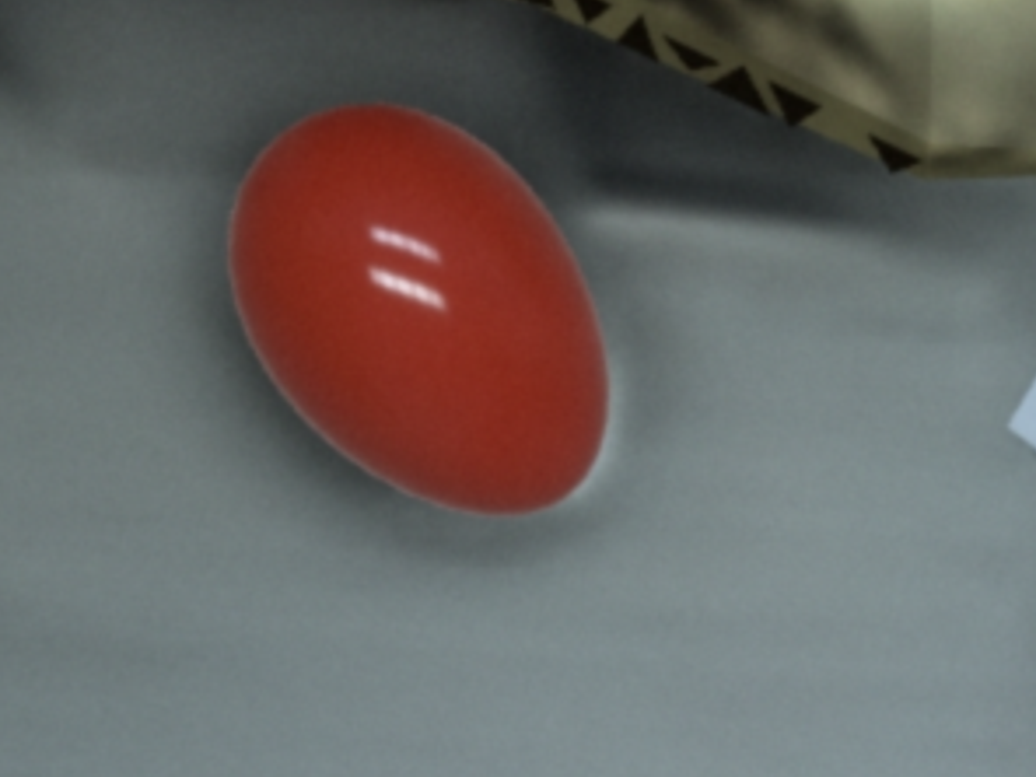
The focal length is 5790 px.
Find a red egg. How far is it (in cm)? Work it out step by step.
Location: (446, 320)
Edges: (266, 150), (587, 472)
Size in the image = √((587 − 266)² + (472 − 150)²) = 455 px
Actual size ≈ 4.0 cm
Depth = focal length × actual size ÷ size in the image = 5790 × 4.0 ÷ 455 = 50.9 cm
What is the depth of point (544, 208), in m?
0.506
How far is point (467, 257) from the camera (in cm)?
49.5
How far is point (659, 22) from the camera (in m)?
0.485
